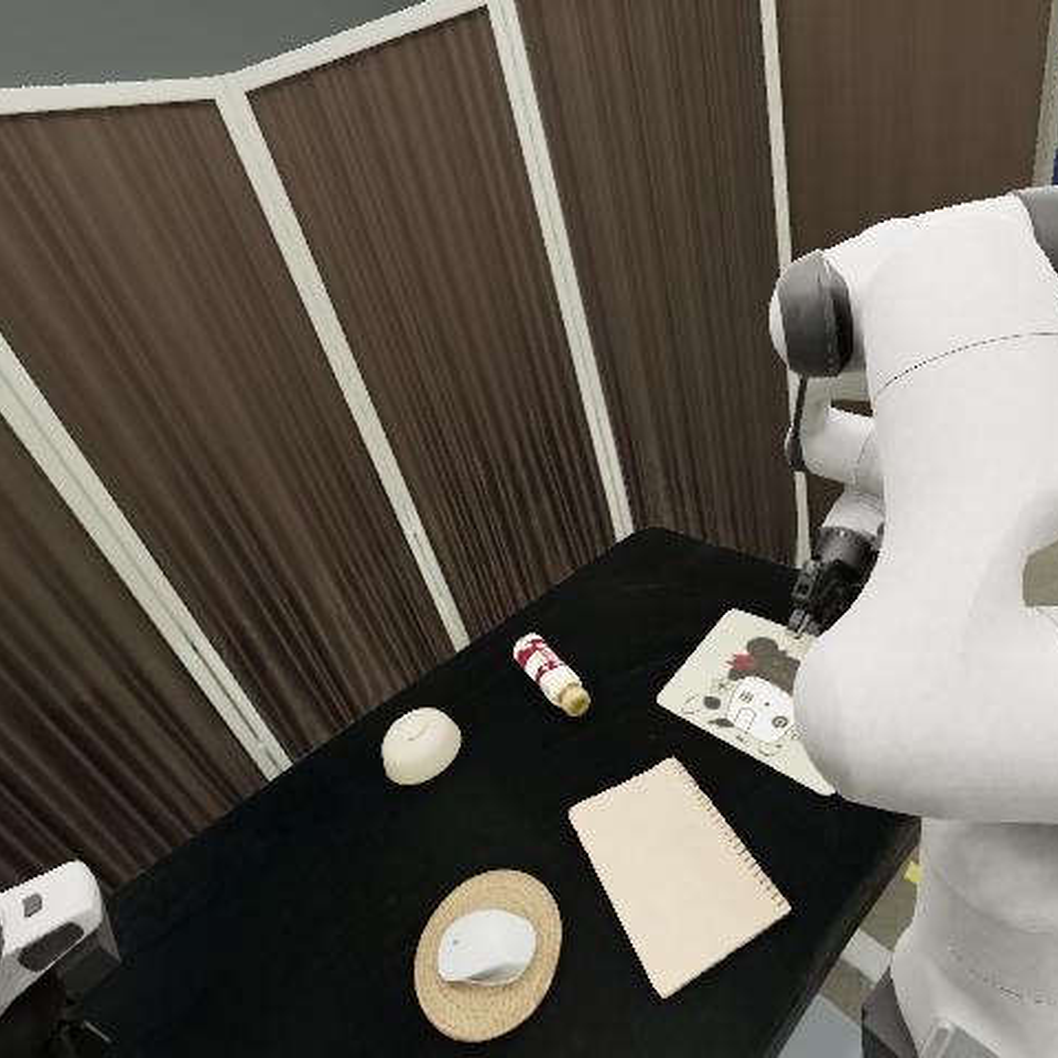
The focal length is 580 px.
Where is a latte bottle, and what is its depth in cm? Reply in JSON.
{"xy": [534, 649], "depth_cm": 93.2}
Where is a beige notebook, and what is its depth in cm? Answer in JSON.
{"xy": [624, 832], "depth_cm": 67.1}
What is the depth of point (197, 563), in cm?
119.8
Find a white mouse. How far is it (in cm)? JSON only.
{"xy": [486, 937], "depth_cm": 57.4}
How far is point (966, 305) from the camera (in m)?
0.325
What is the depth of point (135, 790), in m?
1.182
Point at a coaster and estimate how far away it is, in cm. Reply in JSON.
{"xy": [457, 1017], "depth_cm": 55.2}
